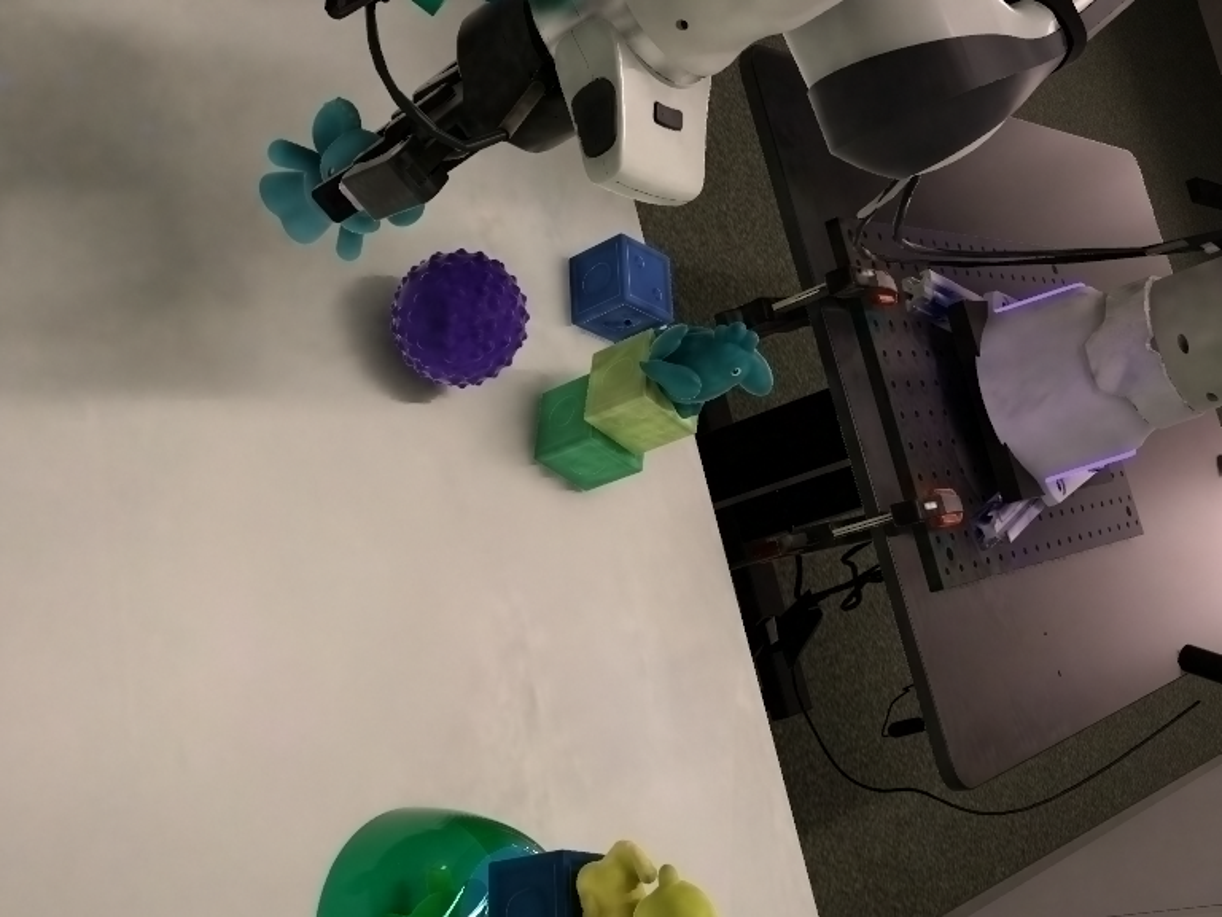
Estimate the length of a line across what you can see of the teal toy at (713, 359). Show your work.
Actual span ≈ 6.8 cm
Endpoints: (652, 379), (755, 347)
Span in the image = sqrt((755 - 652)^2 + (379 - 347)^2) = 108 px
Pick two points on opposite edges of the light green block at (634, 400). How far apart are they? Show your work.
Actual span ≈ 7.5 cm
Endpoints: (610, 345), (655, 448)
Span in the image = sqrt((655 - 610)^2 + (448 - 345)^2) = 112 px
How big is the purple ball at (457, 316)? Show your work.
Actual span ≈ 8.4 cm
Endpoints: (410, 269), (507, 366)
Span in the image = sqrt((507 - 410)^2 + (366 - 269)^2) = 137 px
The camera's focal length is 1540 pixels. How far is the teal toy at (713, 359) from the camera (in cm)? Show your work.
Depth = focal length * actual span / span in the image = 1540 * 6.8 / 108 = 97.0 cm
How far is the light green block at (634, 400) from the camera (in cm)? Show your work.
Depth = focal length * actual span / span in the image = 1540 * 7.5 / 112 = 103.1 cm
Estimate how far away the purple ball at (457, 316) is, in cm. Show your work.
Depth = focal length * actual span / span in the image = 1540 * 8.4 / 137 = 94.4 cm
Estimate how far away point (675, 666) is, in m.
1.10
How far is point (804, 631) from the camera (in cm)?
125.5
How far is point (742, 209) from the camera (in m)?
2.62
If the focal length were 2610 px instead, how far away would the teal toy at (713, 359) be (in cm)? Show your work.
Depth = focal length * actual span / span in the image = 2610 * 6.8 / 108 = 164.3 cm
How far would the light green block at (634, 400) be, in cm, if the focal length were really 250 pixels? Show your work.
Depth = focal length * actual span / span in the image = 250 * 7.5 / 112 = 16.7 cm
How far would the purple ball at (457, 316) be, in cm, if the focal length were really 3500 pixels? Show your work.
Depth = focal length * actual span / span in the image = 3500 * 8.4 / 137 = 214.6 cm
